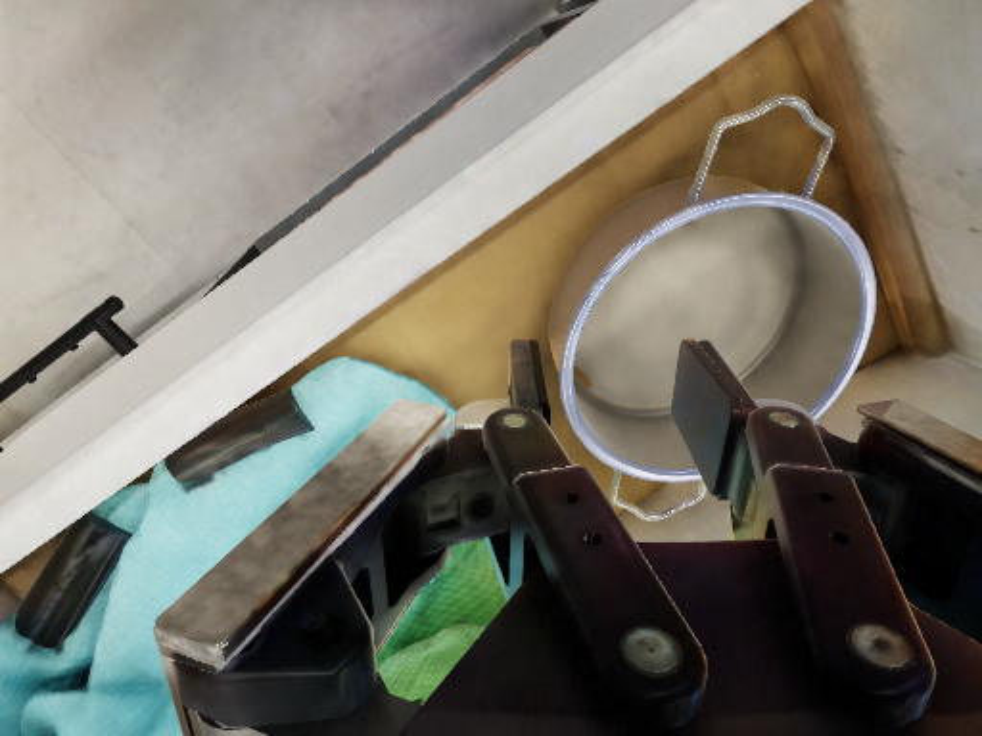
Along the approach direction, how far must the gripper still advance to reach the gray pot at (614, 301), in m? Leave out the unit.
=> 0.058
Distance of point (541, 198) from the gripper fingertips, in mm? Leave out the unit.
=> 64
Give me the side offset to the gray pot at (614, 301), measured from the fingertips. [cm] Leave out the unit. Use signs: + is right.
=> 1.3
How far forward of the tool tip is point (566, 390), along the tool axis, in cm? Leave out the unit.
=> 2.4
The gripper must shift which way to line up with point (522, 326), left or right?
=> left
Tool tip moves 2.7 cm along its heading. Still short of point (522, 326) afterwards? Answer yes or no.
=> yes
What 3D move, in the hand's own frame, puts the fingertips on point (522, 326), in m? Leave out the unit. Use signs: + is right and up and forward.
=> -0.017, -0.011, 0.054
